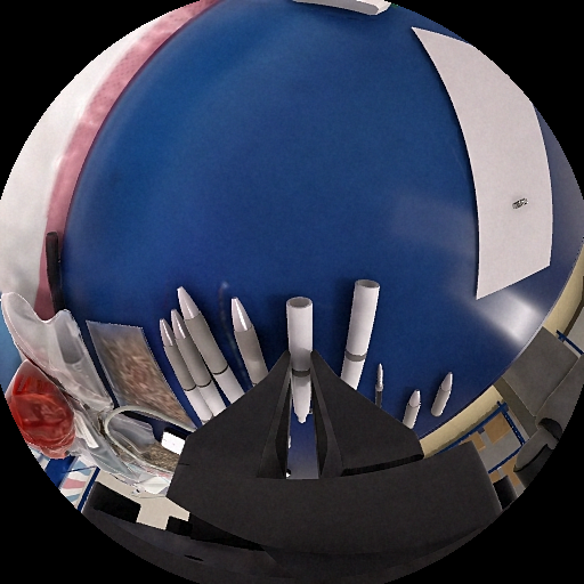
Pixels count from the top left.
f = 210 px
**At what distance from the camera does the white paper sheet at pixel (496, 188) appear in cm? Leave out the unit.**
6.9

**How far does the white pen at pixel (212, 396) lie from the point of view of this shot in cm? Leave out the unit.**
12.1

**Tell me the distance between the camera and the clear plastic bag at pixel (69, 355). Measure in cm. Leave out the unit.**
8.7

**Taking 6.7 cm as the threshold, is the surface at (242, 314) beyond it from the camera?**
yes

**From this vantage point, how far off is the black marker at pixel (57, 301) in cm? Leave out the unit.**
10.0

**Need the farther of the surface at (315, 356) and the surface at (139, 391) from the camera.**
surface at (139, 391)

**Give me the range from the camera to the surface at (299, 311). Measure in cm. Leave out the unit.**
8.9

